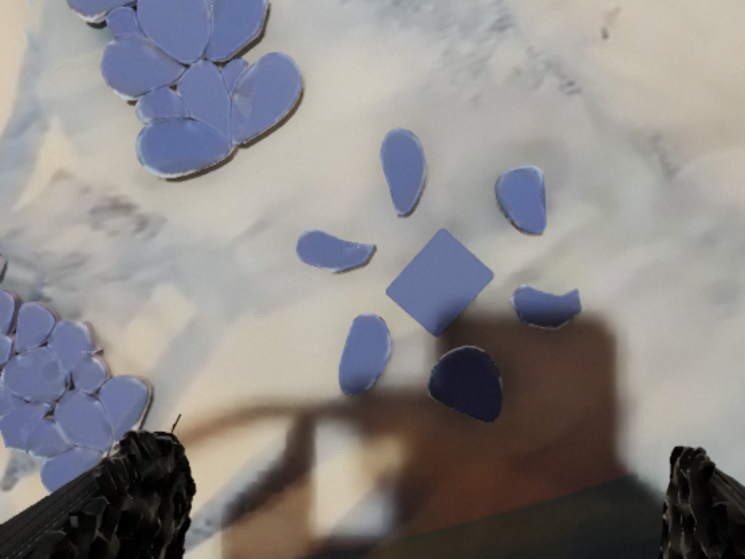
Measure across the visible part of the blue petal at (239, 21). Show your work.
True size ≈ 1.2 cm
Endpoints: (213, 16), (262, 26)
Apparent size = √((262 - 213)² + (26 - 16)²) = 50 px
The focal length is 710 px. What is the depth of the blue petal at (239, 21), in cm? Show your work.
Depth = focal length · true size / apparent size = 710 · 1.2 / 50 = 17.0 cm
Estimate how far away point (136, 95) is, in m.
0.171
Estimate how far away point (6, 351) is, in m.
0.181
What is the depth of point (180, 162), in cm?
17.3
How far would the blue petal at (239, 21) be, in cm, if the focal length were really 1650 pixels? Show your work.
Depth = focal length · true size / apparent size = 1650 · 1.2 / 50 = 39.6 cm
